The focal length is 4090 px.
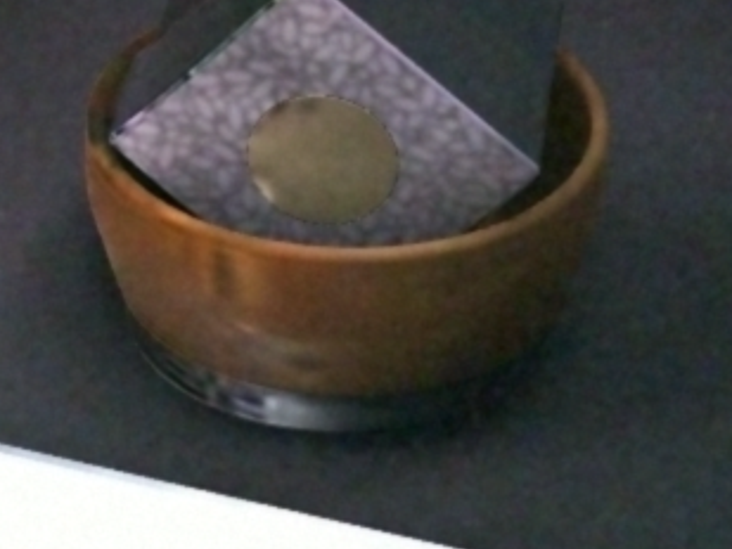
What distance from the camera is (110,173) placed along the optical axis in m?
0.502

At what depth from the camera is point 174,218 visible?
0.494 meters

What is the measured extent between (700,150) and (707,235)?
0.022 metres

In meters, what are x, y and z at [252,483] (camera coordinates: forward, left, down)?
(0.501, 0.014, 0.026)

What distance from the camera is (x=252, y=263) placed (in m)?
0.491

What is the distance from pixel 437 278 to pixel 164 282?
34mm

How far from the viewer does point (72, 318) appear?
53.0cm

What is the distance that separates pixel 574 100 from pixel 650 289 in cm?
3.0

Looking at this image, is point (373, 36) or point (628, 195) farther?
point (628, 195)

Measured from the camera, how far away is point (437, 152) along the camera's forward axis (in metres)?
0.492

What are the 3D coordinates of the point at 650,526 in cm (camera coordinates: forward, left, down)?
(49.5, -3.4, 3.1)

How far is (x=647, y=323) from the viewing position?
1.743 feet

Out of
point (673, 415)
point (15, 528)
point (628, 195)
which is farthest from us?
point (628, 195)

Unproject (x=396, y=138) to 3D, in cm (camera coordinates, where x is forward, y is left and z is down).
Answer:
(49.1, -0.4, -1.6)

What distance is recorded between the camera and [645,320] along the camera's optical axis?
532 millimetres

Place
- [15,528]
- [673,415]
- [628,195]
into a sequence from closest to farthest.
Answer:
[15,528]
[673,415]
[628,195]

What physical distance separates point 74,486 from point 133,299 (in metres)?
0.033

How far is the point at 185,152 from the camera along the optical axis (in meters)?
0.496

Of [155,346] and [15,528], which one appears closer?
[15,528]

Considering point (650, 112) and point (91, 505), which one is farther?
point (650, 112)

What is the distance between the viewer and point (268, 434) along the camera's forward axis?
510 millimetres

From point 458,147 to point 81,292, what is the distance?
68 mm
